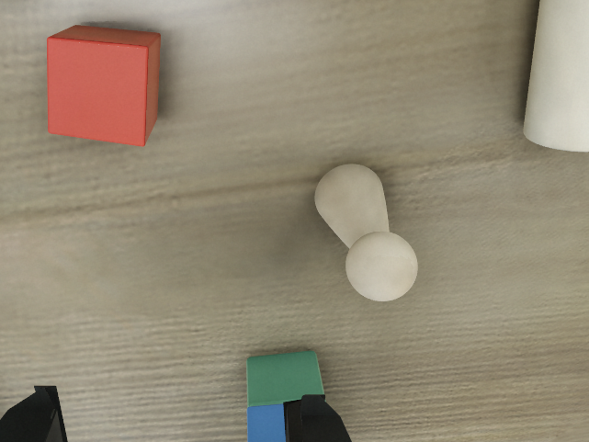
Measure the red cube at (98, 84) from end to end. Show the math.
Actual span ≈ 3.5 cm
Opposite edges: (46, 79), (157, 90)
Span in the image = √((157 − 46)² + (90 − 79)²) = 112 px
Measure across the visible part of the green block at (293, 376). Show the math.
Actual span ≈ 2.9 cm
Opposite edges: (247, 382), (320, 373)
Span in the image = √((320 − 247)² + (382 − 373)²) = 74 px
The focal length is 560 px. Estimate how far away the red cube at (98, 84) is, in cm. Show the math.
Depth = focal length × actual span / span in the image = 560 × 3.5 / 112 = 17.5 cm
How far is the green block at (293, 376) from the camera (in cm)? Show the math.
Depth = focal length × actual span / span in the image = 560 × 2.9 / 74 = 21.9 cm
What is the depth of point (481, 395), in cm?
24.8
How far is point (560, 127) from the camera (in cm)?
17.0
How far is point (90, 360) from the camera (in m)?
0.240
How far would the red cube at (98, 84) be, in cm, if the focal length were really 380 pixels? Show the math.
Depth = focal length × actual span / span in the image = 380 × 3.5 / 112 = 11.9 cm
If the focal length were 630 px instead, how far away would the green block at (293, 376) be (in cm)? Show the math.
Depth = focal length × actual span / span in the image = 630 × 2.9 / 74 = 24.7 cm
